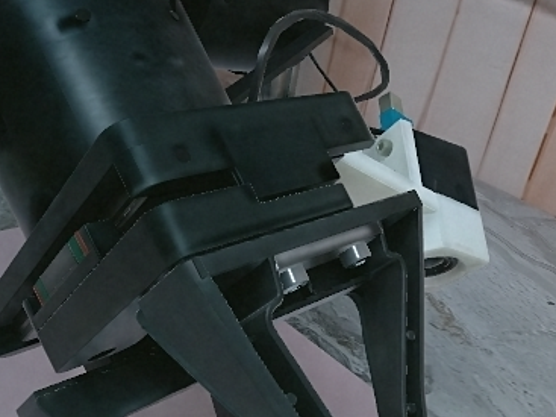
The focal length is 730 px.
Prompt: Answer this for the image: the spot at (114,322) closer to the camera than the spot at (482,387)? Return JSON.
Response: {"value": true}

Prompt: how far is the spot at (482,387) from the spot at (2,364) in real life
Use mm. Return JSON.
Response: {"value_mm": 224}

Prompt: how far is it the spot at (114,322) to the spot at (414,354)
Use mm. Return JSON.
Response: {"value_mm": 65}

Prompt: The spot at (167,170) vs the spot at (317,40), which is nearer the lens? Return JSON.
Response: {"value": "spot at (167,170)"}

